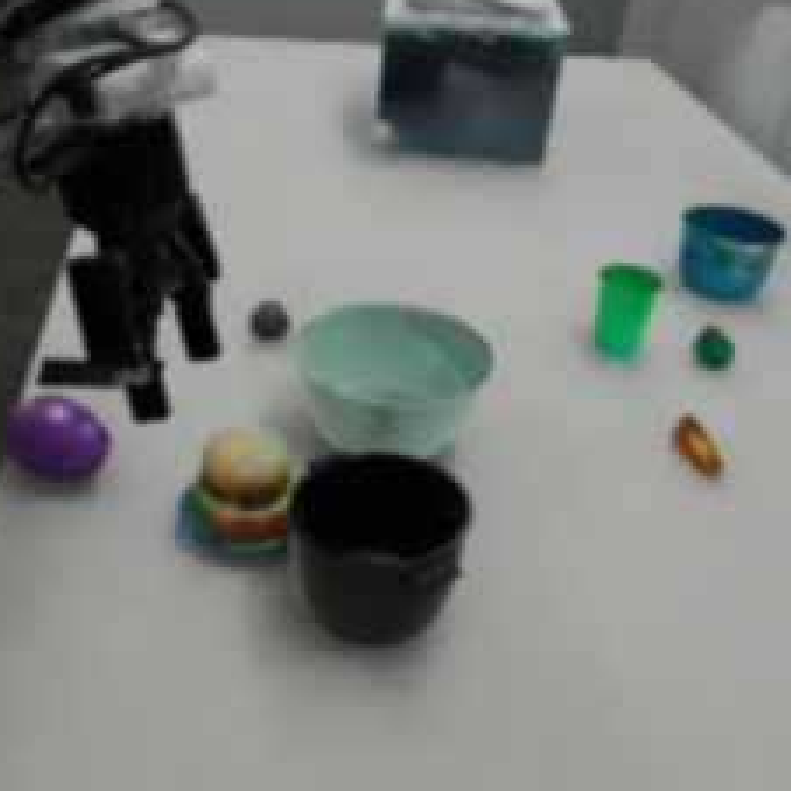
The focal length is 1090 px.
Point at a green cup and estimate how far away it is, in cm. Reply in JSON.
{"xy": [614, 334], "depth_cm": 105.1}
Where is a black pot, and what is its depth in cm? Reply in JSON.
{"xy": [369, 572], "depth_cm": 65.9}
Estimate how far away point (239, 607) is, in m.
0.73
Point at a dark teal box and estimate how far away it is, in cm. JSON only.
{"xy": [460, 117], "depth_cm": 148.6}
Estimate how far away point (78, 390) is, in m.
0.95
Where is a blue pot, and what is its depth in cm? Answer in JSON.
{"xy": [708, 264], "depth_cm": 116.9}
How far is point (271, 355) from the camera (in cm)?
102.1
